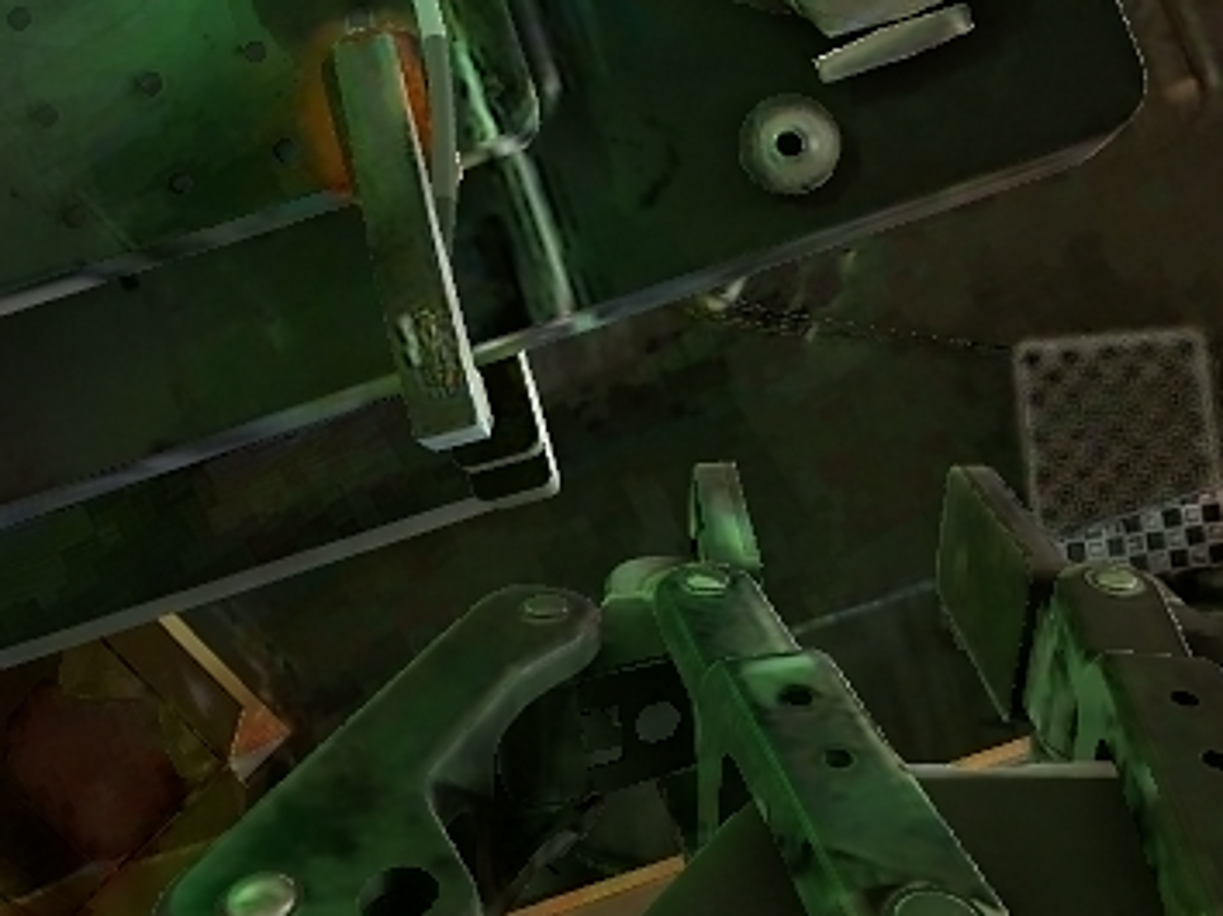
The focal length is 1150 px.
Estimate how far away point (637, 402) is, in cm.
118.0
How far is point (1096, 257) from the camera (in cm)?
119.5
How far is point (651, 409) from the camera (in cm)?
117.9
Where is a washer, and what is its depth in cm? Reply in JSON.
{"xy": [789, 171], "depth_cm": 27.8}
